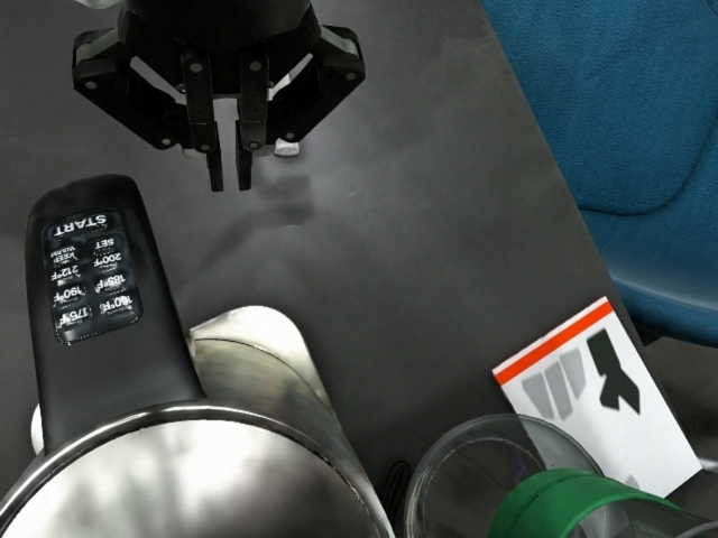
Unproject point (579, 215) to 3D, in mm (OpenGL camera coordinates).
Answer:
(160, 39, -471)

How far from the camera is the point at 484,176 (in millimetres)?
458

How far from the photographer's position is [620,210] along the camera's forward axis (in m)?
1.01

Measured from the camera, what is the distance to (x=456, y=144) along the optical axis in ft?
1.50

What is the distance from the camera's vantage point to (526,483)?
33.3 cm

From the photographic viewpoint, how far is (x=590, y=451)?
448 mm

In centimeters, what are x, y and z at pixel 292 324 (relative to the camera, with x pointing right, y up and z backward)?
(-4.1, -3.4, -40.3)

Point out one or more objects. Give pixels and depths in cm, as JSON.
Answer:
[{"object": "black cable", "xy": [405, 469], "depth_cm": 41.8}]

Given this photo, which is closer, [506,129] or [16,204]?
[16,204]

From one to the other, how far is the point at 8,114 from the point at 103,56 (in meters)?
0.16

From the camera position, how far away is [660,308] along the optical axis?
56.1 centimetres

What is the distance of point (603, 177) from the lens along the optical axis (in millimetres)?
1015

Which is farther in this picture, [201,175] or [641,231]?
[641,231]

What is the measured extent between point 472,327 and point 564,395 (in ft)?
0.26

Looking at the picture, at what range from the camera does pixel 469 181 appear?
45.6cm

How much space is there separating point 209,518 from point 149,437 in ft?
0.09

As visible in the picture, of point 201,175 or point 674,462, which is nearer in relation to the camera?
point 201,175

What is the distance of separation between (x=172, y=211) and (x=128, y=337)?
0.785 ft
